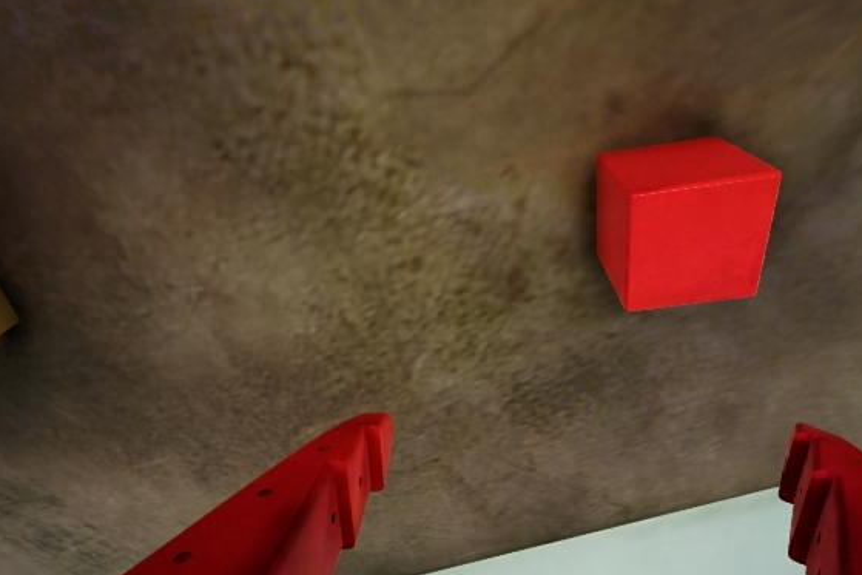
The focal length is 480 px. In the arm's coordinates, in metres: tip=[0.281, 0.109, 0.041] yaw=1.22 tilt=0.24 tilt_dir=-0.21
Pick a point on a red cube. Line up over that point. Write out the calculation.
Red cube: pixel (713, 196)
Where the gripper would land: (482, 209)
Error right in the image ≈ 0.056 m
Error up in the image ≈ 0.017 m
Image right, in the arm's axes = (cos(yaw), sin(yaw)) = (cos(1.22), sin(1.22)) = (0.344, 0.939)
Image up, in the arm's axes = (-sin(yaw), cos(yaw)) = (-0.939, 0.344)
Move = error right × image right + error up × image up = 0.056 × (0.344, 0.939) + 0.017 × (-0.939, 0.344) = (0.003, 0.058) m
New position = tip + move = (0.281, 0.109) + (0.003, 0.058) = (0.284, 0.167) m
Distance to move = √(0.003² + 0.058²) = 0.058 m
Already lined up (within 0.02 m)? 0.058 ≥ 0.02, so no
